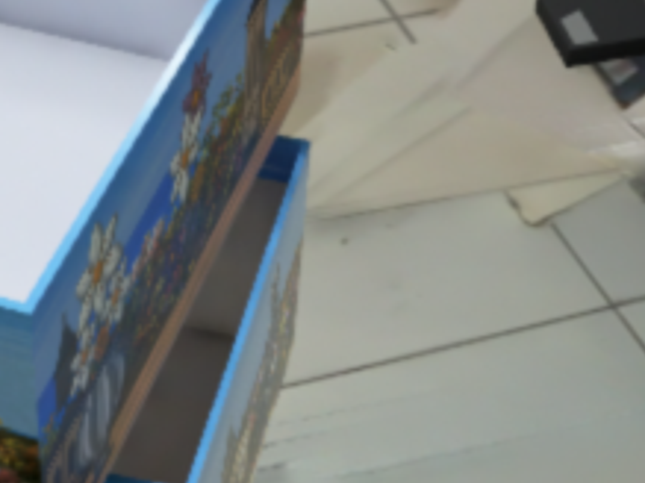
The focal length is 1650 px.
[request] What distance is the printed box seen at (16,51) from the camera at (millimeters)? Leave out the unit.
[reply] 534
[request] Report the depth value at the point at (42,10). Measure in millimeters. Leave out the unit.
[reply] 536
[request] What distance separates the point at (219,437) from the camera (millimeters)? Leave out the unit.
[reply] 435
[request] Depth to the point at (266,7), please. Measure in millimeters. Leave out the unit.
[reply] 457
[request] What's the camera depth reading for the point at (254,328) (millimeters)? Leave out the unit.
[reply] 465
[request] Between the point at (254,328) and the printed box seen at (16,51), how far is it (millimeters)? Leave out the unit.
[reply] 138
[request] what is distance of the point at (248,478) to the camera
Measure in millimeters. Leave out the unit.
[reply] 519
